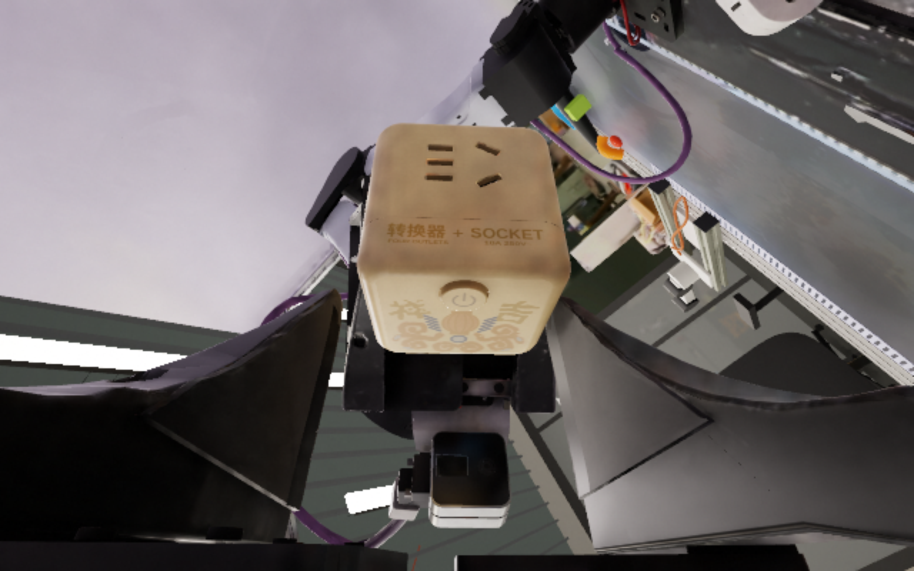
From where the picture was taken, the tan cube socket adapter is about 0.107 metres away.
The breadth of the tan cube socket adapter is about 0.054 metres.
